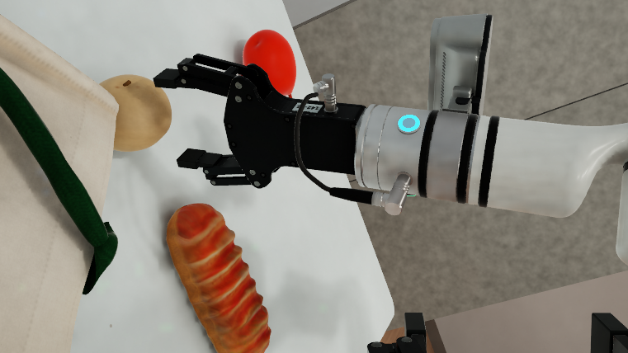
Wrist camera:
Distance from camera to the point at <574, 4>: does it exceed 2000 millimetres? No.
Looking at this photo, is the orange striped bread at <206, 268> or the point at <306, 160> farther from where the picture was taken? The orange striped bread at <206, 268>.
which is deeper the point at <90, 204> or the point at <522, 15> The point at <522, 15>.
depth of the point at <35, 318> 260 millimetres.
